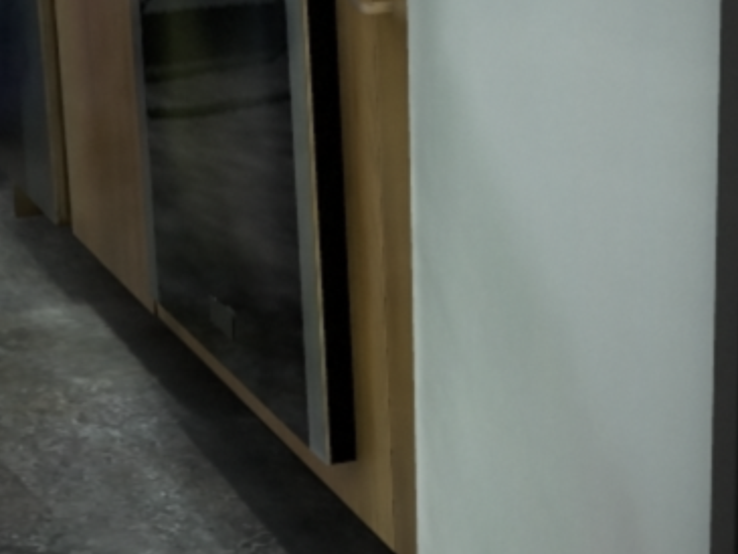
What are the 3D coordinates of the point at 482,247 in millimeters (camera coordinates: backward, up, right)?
(-820, 12, 48)

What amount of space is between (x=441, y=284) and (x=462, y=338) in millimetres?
29

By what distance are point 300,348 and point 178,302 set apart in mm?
414

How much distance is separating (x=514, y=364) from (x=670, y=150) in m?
0.168

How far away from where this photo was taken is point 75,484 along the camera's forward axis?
202.0 cm

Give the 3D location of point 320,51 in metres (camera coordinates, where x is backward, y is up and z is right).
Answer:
(-1.514, 0.177, -0.038)

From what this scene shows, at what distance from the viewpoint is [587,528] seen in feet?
2.476

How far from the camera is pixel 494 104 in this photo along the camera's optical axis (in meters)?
0.791

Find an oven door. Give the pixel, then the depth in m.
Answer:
(233, 275), 1.795 m

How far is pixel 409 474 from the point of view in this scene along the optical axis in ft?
4.868

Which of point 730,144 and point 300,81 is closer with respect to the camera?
point 730,144

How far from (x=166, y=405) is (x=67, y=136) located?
0.511 meters

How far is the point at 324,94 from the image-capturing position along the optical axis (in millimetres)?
1523

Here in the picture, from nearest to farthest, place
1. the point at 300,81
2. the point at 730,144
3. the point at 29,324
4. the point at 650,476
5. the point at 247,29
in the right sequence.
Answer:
the point at 730,144 < the point at 650,476 < the point at 300,81 < the point at 247,29 < the point at 29,324

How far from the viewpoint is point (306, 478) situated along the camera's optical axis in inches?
79.10

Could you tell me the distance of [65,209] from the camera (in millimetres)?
2644

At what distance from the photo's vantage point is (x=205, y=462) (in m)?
2.068

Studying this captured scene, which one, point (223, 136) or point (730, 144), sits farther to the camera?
point (223, 136)
